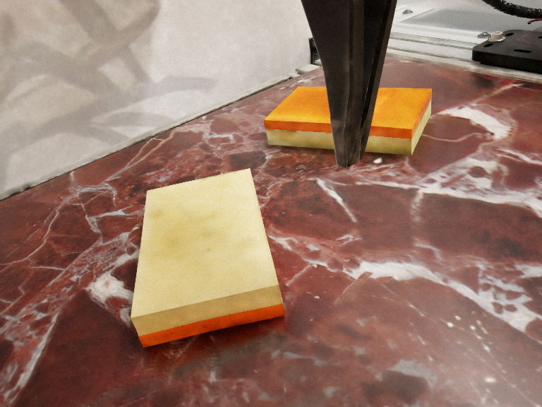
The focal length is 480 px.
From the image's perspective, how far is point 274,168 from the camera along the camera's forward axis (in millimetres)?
356

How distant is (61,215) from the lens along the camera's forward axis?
1.145 ft

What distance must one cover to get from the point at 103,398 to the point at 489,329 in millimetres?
170

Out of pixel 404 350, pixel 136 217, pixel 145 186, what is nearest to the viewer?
pixel 404 350

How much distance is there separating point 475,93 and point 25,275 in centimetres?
36.8

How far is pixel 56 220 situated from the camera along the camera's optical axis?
345mm

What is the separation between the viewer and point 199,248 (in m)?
0.254

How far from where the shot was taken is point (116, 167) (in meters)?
0.402

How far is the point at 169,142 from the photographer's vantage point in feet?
1.399

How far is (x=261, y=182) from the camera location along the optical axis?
1.123 feet

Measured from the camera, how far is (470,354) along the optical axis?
0.653ft

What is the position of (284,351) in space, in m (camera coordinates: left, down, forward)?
(-0.006, 0.066, 0.216)

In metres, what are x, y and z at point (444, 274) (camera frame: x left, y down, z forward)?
(-0.086, 0.035, 0.239)

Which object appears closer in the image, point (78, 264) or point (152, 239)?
point (152, 239)

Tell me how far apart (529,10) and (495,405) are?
42.2 cm

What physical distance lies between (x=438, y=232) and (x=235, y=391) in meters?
0.140

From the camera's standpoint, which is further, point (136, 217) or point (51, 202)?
point (51, 202)
